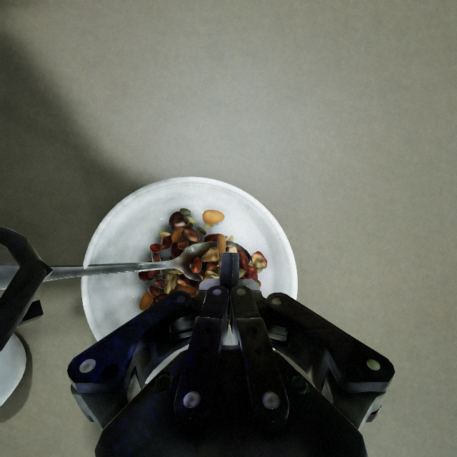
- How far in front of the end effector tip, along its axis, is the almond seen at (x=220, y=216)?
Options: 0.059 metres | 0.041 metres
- 0.059 metres
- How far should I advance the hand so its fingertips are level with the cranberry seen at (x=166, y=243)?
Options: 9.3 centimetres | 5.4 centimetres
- 5.4 centimetres
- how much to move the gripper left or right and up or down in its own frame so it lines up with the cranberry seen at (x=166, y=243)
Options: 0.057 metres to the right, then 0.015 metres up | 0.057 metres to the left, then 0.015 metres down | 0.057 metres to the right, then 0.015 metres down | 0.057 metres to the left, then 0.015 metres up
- 0.057 metres to the left, then 0.015 metres down
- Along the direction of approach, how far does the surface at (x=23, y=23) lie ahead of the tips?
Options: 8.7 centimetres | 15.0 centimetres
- 15.0 centimetres
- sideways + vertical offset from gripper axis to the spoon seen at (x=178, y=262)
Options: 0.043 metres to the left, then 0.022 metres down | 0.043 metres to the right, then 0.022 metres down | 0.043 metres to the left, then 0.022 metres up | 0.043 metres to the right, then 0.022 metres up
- 0.043 metres to the left, then 0.022 metres down
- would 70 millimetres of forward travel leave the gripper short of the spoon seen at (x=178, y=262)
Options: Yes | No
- No
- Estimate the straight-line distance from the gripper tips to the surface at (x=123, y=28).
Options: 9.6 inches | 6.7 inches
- 9.6 inches
